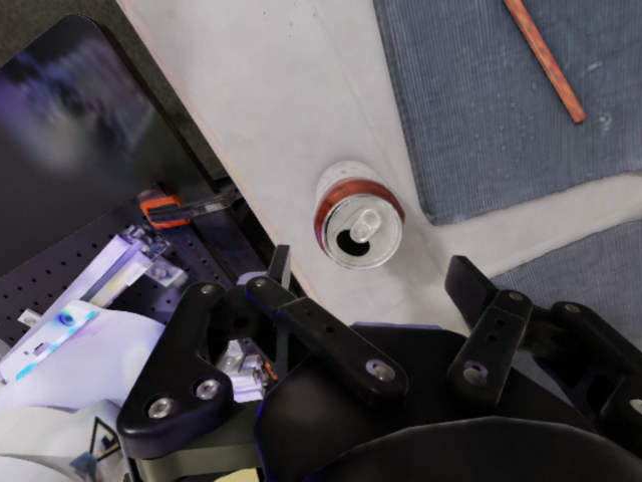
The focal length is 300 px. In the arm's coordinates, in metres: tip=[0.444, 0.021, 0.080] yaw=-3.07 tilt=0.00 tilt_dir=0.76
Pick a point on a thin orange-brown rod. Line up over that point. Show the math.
Thin orange-brown rod: pixel (540, 48)
Where the gripper would land: (361, 234)
Offset right in the image ≈ 0.149 m
Offset up in the image ≈ 0.137 m
Image right, in the arm's axes = (cos(yaw), sin(yaw)) = (cos(-3.07), sin(-3.07)) = (-0.997, -0.072)
Image up, in the arm's axes = (-sin(yaw), cos(yaw)) = (0.072, -0.997)
Move = offset right × image right + offset up × image up = 0.149 × (-0.997, -0.072) + 0.137 × (0.072, -0.997) = (-0.139, -0.147) m
Goal = tip + move = (0.444, 0.021) + (-0.139, -0.147) = (0.305, -0.126) m
Length of the move = √((-0.139)² + (-0.147)²) = 0.202 m
Lined up to begin with (within 0.02 m)? 0.202 ≥ 0.02, so no
